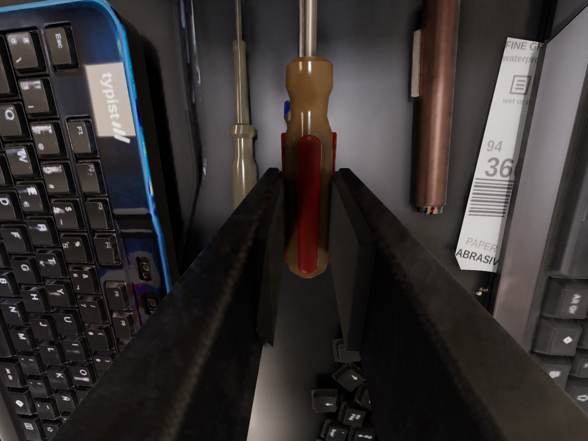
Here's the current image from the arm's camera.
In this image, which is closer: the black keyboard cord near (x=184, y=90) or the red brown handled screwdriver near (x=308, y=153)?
The red brown handled screwdriver.

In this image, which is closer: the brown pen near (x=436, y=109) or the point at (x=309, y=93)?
The point at (x=309, y=93).

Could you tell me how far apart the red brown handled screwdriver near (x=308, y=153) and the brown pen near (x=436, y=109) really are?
Approx. 84 mm.

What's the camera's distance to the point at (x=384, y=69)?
Approx. 127 mm.

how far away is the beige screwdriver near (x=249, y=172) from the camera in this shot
Approx. 131 mm.

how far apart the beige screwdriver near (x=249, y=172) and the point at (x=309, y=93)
Approx. 69 mm.

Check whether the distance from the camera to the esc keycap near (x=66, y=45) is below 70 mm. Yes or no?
No.

